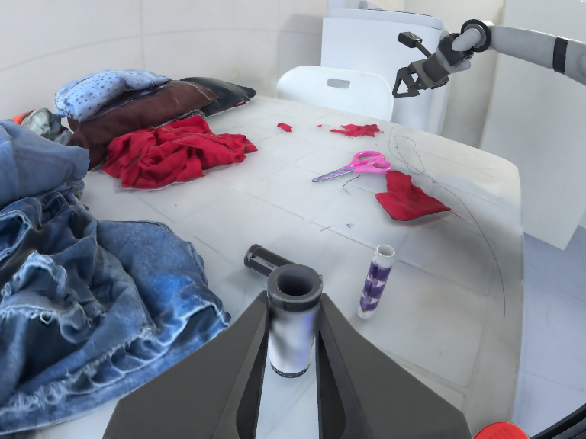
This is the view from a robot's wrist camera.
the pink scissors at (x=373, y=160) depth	38.6 cm
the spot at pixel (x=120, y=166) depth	35.2 cm
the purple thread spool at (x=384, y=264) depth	15.6 cm
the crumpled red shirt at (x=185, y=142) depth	35.9 cm
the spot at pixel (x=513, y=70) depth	112.7 cm
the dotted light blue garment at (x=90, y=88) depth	34.6 cm
